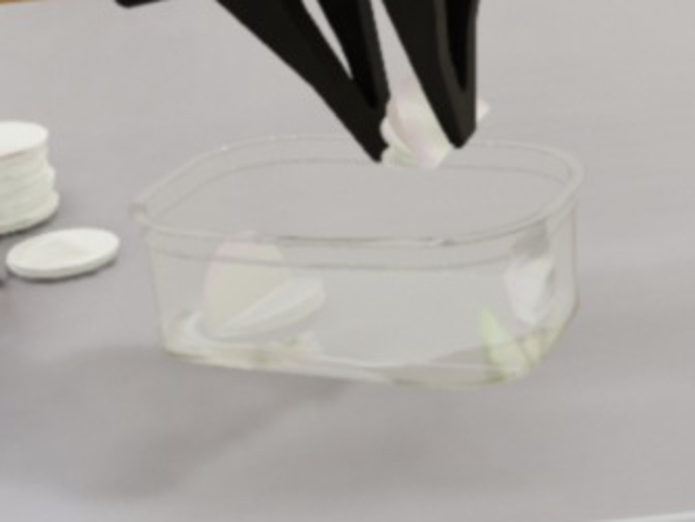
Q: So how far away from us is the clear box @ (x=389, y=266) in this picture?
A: 19.7 inches
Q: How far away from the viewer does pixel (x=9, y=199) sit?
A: 26.6 inches
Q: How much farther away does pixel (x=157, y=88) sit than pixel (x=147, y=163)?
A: 4.5 inches
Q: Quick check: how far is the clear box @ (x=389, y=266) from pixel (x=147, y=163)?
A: 10.6 inches
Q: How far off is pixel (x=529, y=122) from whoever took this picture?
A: 29.7 inches
